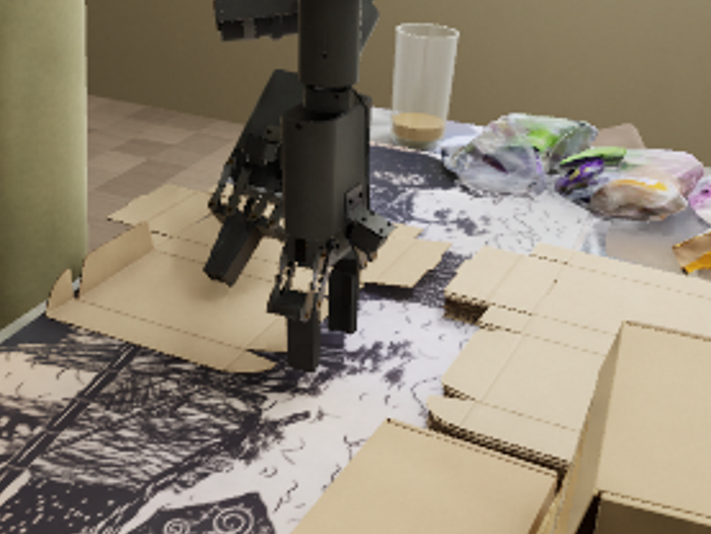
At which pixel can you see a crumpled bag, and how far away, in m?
[530,145], 1.311 m

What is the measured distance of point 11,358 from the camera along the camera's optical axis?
0.89 meters

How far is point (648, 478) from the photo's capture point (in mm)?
525

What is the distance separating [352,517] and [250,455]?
0.14m

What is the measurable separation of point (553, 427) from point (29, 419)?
383 millimetres

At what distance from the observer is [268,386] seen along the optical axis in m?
0.88

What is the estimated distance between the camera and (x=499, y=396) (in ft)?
2.78

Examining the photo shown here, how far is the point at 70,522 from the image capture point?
717mm

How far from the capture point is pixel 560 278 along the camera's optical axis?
1.05 meters

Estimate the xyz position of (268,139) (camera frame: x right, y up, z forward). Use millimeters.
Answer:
(-83, 120, 1024)

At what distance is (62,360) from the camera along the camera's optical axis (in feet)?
2.93

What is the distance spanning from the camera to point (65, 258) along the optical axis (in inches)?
46.04

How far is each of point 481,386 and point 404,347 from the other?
114mm

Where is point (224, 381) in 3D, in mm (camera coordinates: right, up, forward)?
(-105, -90, 884)

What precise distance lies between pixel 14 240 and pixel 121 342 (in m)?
0.27
